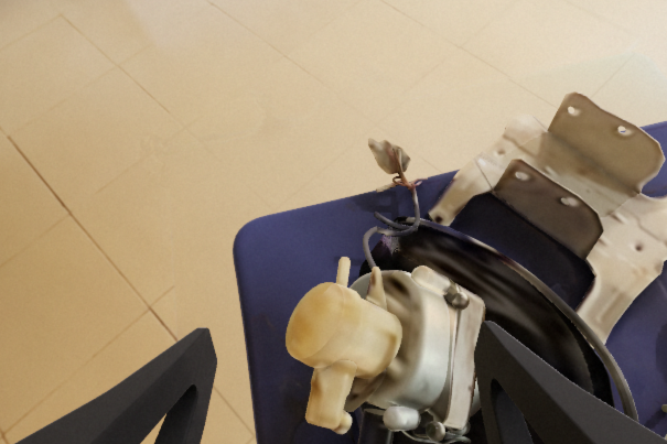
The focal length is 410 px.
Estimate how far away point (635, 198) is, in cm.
31.6
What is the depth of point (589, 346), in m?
0.20
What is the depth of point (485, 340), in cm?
10.6
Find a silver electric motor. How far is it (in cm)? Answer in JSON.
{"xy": [405, 314], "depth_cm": 19.5}
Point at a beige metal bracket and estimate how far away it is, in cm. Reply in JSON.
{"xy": [628, 230], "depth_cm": 30.6}
